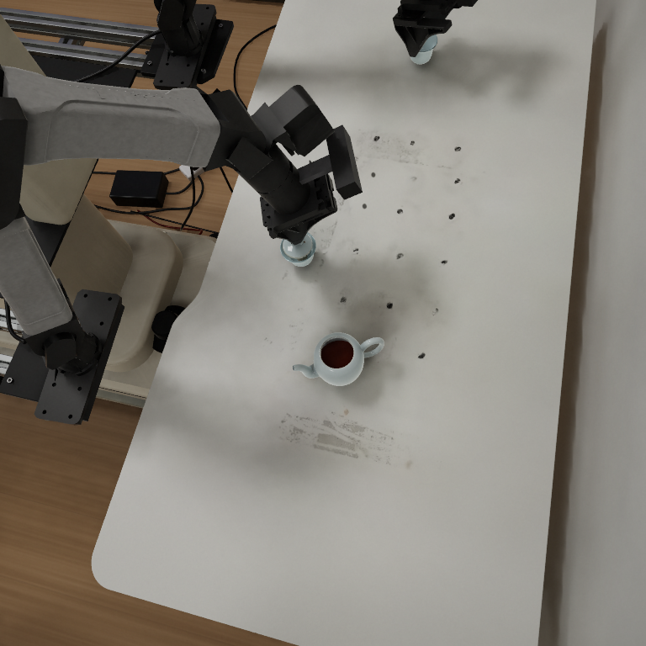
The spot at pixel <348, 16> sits 105.2 centimeters from the camera.
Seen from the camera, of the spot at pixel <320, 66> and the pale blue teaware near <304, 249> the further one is the spot at pixel <320, 66>.
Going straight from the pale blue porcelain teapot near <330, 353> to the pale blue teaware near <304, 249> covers 16.9 centimeters.
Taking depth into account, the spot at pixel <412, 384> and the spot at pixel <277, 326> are 22.4 centimeters apart.
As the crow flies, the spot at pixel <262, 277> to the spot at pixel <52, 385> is 34.6 centimeters.
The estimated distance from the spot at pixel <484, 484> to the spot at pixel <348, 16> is 89.7 centimeters.
